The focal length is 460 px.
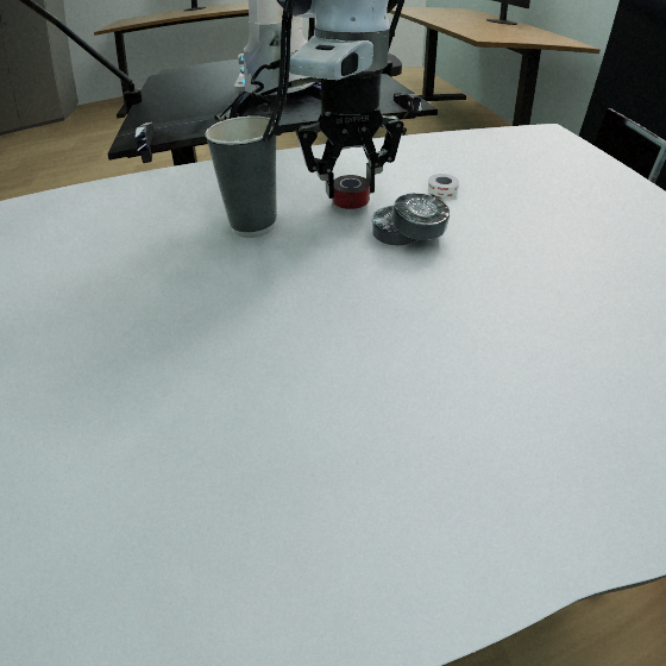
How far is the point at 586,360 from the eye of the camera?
1.288 ft

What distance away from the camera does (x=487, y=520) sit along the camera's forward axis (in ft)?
0.995

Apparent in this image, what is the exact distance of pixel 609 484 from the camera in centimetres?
30.3

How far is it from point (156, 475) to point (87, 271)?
0.313 metres

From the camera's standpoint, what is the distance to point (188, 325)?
1.521 feet

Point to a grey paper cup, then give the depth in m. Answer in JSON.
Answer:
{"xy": [250, 215], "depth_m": 0.541}

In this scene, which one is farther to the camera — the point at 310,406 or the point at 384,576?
the point at 310,406

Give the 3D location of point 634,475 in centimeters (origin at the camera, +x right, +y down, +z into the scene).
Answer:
(23.1, 12.9, 30.3)

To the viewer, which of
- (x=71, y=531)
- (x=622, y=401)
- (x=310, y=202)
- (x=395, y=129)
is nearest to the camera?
(x=71, y=531)

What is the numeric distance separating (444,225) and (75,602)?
520mm

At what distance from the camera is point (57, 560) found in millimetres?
287

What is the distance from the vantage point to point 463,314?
45.3 centimetres

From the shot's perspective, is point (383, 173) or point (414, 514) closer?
point (414, 514)

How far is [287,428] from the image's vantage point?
0.375m

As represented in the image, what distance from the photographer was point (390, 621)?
261 millimetres

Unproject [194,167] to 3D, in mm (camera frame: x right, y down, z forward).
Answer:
(-247, -270, 730)

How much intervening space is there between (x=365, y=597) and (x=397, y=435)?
135mm

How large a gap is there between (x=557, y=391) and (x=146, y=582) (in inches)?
14.40
